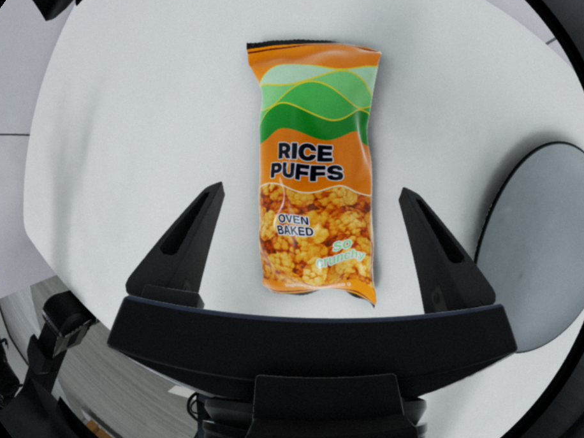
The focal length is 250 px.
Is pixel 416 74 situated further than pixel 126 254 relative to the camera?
No

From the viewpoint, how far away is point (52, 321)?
26.6 centimetres

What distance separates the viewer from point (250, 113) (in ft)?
0.669

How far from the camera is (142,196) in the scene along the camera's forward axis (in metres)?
0.243

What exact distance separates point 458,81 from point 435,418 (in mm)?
394

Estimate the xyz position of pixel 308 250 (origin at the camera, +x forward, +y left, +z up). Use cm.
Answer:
(16.9, -1.1, -2.2)

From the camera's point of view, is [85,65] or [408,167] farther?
[85,65]

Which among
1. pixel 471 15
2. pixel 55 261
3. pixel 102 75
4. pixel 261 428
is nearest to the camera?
pixel 261 428

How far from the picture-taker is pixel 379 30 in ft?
0.550

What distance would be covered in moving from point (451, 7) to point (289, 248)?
272 millimetres

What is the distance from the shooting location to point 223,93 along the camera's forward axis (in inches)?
8.10

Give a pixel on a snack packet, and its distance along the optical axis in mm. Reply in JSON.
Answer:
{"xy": [294, 185], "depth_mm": 163}

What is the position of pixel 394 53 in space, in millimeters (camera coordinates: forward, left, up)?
(169, -87, 141)

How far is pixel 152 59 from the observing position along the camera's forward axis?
8.44 inches

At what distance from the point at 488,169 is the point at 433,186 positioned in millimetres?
59

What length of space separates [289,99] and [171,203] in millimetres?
161

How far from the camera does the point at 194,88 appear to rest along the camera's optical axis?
21.0 centimetres

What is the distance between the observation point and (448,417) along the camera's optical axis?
8.57 inches
